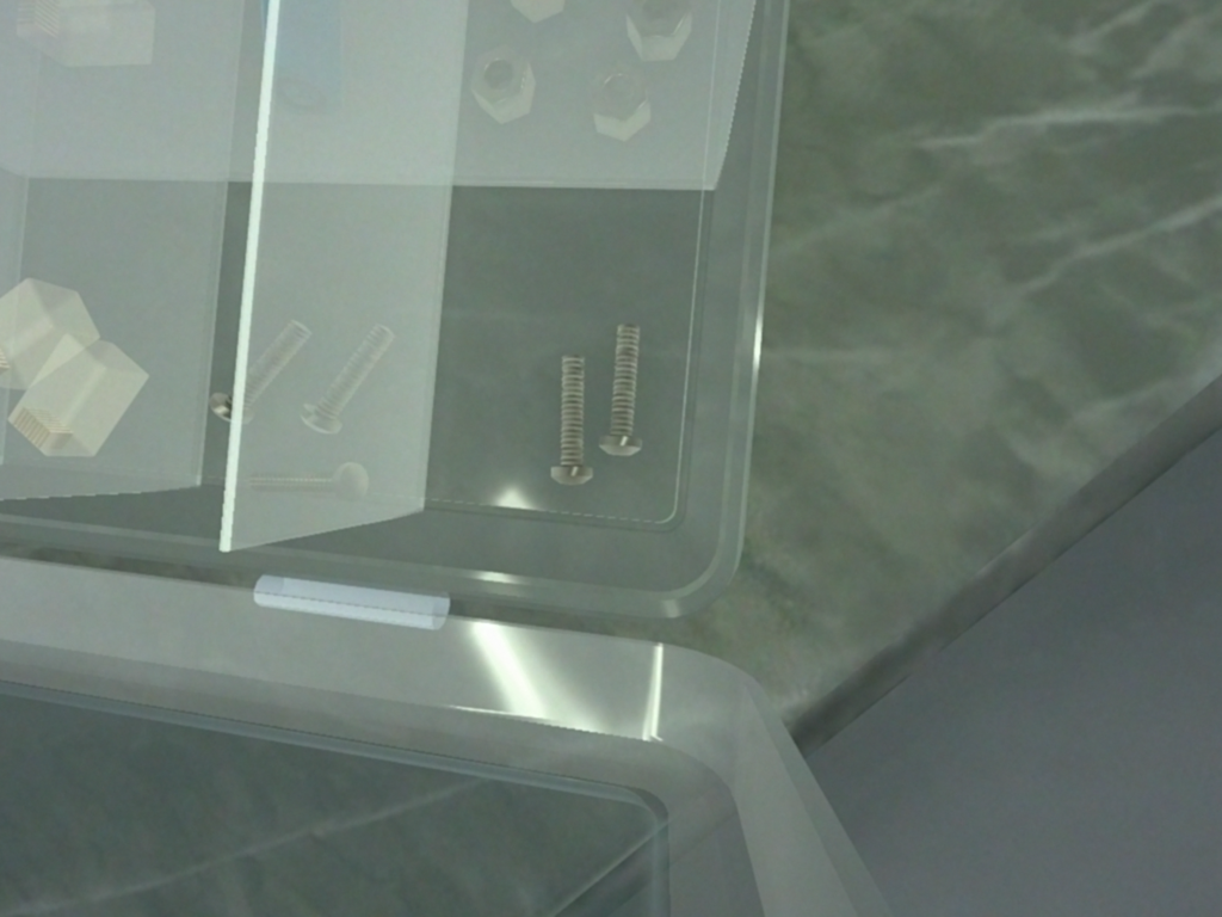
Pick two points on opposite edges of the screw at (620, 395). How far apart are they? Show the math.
Physical size ≈ 2.3 cm
Opposite edges: (620, 324), (620, 454)
Size in the image = 454 − 324 = 130 px
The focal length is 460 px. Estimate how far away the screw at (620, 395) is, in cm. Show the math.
Depth = focal length × physical size ÷ size in the image = 460 × 2.3 ÷ 130 = 8.1 cm
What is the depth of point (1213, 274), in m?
0.075
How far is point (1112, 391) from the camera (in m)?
0.077
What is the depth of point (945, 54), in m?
0.080
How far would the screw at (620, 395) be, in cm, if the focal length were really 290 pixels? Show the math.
Depth = focal length × physical size ÷ size in the image = 290 × 2.3 ÷ 130 = 5.1 cm
